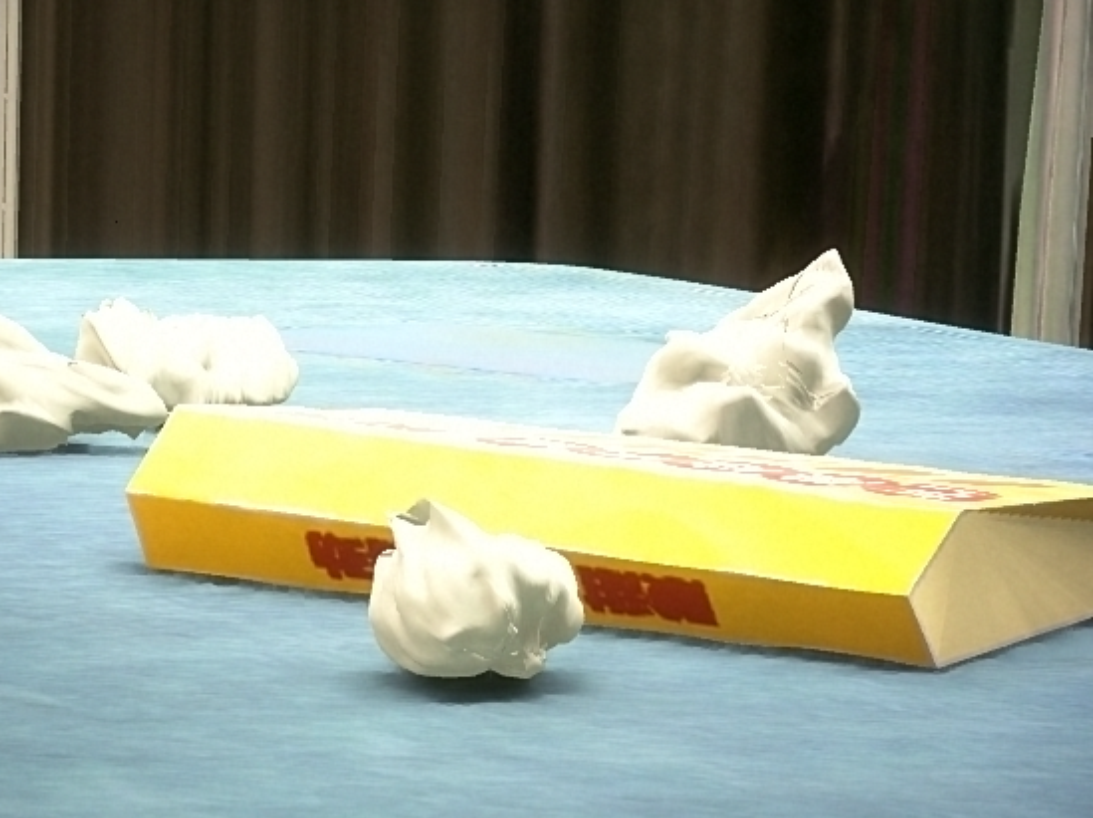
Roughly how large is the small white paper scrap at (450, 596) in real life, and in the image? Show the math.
Real span ≈ 3.1 cm
Edge pixels: (374, 568), (569, 642)
Apparent span = √((569 − 374)² + (642 − 568)²) = 209 px
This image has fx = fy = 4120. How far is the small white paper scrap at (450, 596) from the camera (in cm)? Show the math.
Distance = focal length × real span ÷ apparent span = 4120 × 3.1 ÷ 209 = 61.1 cm
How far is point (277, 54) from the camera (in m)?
1.761
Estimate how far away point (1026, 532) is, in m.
0.636
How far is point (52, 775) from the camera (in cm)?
50.4
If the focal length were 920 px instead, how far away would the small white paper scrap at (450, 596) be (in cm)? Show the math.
Distance = focal length × real span ÷ apparent span = 920 × 3.1 ÷ 209 = 13.6 cm
